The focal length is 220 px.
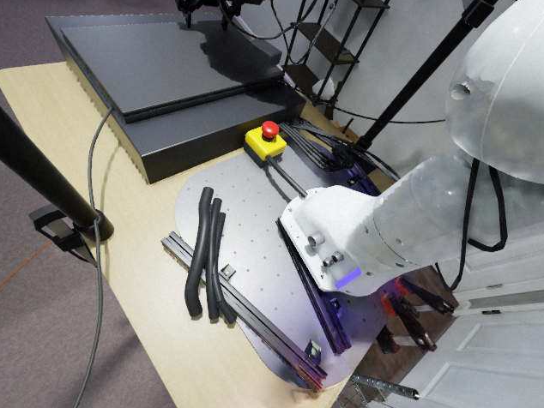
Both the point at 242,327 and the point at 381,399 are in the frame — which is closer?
the point at 242,327

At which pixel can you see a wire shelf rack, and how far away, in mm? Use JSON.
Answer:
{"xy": [408, 394], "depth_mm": 561}

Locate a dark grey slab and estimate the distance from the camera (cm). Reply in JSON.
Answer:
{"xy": [139, 52], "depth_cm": 45.3}

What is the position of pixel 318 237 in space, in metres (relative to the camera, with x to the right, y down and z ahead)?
(0.075, 0.053, 0.353)

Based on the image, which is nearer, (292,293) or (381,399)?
(292,293)

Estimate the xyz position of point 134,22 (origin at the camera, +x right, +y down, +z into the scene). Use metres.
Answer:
(-0.340, -0.448, 0.544)

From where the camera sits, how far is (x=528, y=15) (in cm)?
10.5

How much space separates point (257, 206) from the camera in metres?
0.472

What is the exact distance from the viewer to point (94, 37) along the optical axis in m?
0.440

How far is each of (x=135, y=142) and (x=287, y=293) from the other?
0.374 m

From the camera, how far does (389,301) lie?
0.435 m

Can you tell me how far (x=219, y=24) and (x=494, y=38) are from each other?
679mm

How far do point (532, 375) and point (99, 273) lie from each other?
1.617 meters

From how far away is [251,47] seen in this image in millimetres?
585

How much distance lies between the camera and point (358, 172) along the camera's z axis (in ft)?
1.886

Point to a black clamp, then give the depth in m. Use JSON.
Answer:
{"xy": [393, 343], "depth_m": 0.460}

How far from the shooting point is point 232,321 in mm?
331

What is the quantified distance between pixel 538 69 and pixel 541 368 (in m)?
1.526

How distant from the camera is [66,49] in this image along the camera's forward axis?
0.441 metres

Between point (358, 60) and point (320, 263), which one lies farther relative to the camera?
point (358, 60)

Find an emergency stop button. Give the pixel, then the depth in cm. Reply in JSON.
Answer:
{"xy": [271, 145], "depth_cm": 49.1}
